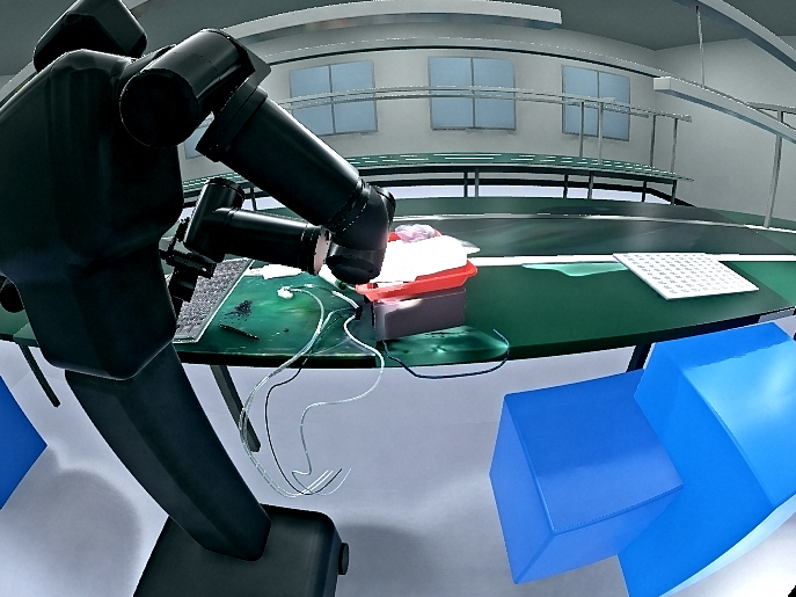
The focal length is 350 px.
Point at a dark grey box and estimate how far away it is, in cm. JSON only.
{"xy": [388, 324], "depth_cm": 60.7}
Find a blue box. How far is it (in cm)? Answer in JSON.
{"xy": [561, 474], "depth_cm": 61.5}
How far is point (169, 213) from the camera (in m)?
0.35
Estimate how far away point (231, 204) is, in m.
0.50
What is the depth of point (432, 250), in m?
0.71
